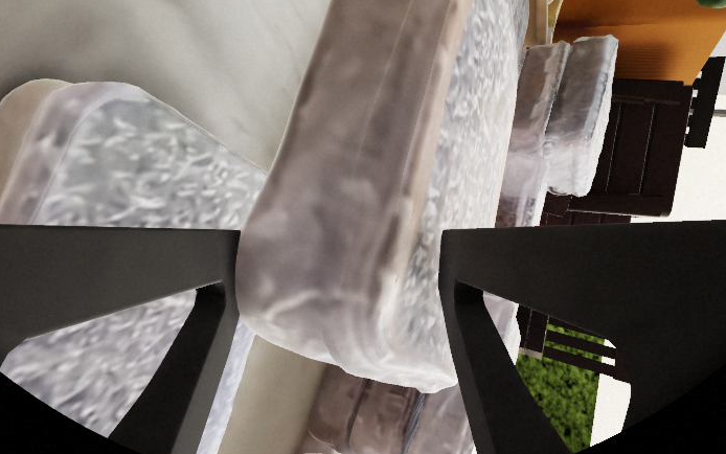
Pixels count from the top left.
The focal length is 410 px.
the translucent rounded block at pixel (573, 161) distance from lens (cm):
38.1
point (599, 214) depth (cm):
127.0
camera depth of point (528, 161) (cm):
36.6
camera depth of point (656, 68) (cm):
120.9
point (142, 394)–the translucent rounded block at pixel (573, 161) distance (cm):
40.2
